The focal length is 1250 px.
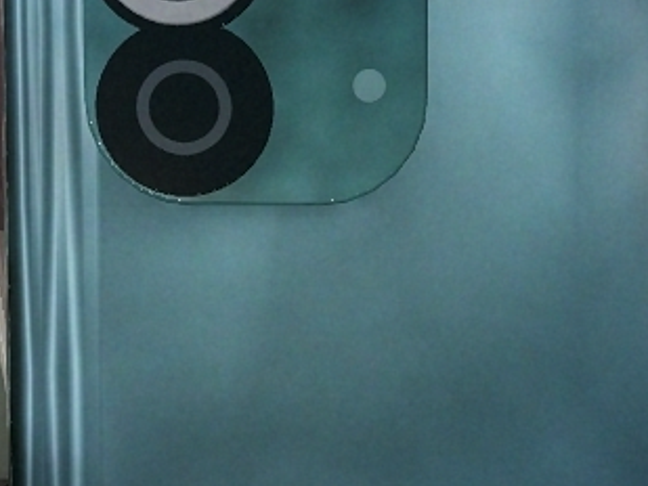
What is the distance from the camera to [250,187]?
11.5 cm

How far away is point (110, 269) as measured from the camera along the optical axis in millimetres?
117

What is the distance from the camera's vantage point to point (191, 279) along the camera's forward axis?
0.384 ft

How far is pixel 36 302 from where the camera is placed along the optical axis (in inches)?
4.66

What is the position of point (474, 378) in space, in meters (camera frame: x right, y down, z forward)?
(0.014, 0.013, 0.117)

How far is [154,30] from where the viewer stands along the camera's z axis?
0.11 metres

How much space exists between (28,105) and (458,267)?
4.3 cm

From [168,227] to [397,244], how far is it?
0.02 m

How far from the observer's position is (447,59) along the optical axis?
0.377ft

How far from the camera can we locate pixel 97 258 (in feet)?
0.38

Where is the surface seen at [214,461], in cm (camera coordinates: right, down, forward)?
(-1.0, 2.1, 11.8)

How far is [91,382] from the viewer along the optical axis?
0.386 ft

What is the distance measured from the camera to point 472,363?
0.383 feet

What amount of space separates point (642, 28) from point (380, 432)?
45mm

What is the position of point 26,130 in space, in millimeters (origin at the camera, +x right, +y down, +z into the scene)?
(-28, -10, 117)

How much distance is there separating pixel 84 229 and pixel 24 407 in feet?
0.06

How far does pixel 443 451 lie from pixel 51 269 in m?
0.04

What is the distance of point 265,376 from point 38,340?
2.2 cm
